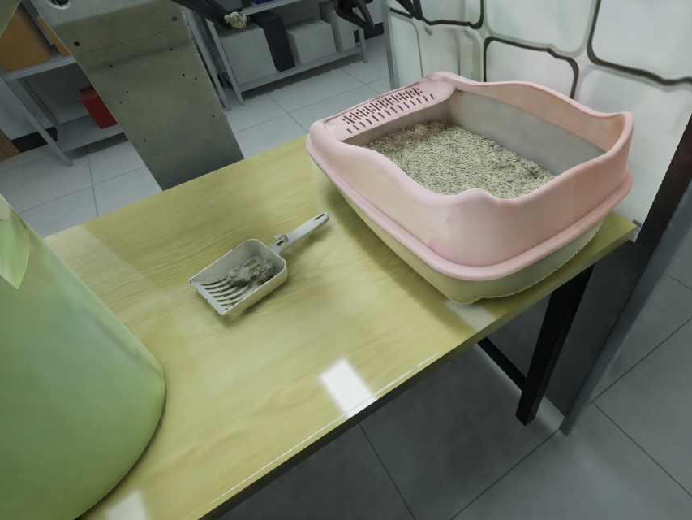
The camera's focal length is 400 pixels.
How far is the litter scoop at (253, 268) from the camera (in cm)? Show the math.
Actual span ≈ 21.3 cm
Endpoints: (207, 301), (329, 217)
Span in pixels = √((329 − 207)² + (301 − 217)²) = 148 px
Depth = focal length × actual span ÷ span in pixels = 400 × 21.3 ÷ 148 = 57.6 cm
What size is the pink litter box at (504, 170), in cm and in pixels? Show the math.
Actual span ≈ 33.6 cm
Endpoints: (369, 226), (634, 117)
Span in pixels = √((634 − 369)² + (226 − 117)²) = 287 px
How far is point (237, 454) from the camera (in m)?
0.419
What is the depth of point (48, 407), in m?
0.320
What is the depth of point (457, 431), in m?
1.147
